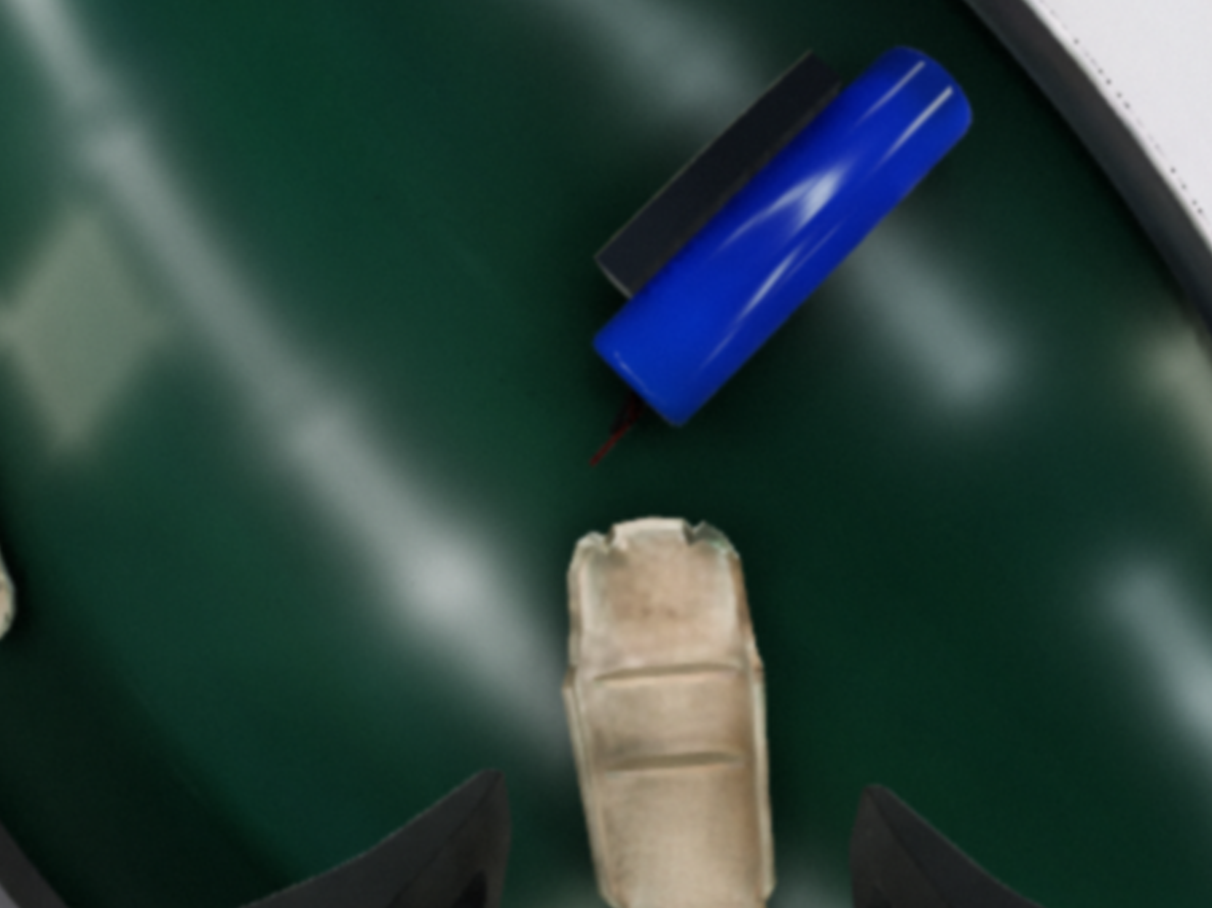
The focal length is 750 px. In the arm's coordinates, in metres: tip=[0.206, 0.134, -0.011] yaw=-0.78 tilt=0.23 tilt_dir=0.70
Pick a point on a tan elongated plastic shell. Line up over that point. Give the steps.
Tan elongated plastic shell: pixel (691, 887)
Where the gripper would land: (682, 750)
Error right in the picture ~ 0.002 m
Error up in the picture ~ -0.030 m
Picture right, in the arm's axes = (cos(yaw), sin(yaw)) = (cos(-0.78), sin(-0.78)) = (0.711, -0.703)
Picture up, in the arm's axes = (-sin(yaw), cos(yaw)) = (0.703, 0.711)
Move = error right * picture right + error up * picture up = 0.002 * (0.711, -0.703) + (-0.030) * (0.703, 0.711) = (-0.020, -0.023) m
Goal = tip + move = (0.206, 0.134) + (-0.020, -0.023) = (0.186, 0.111) m
Length of the move = sqrt((-0.020)**2 + (-0.023)**2) = 0.030 m
Lined up already (within 0.02 m)? 0.030 >= 0.02, so no
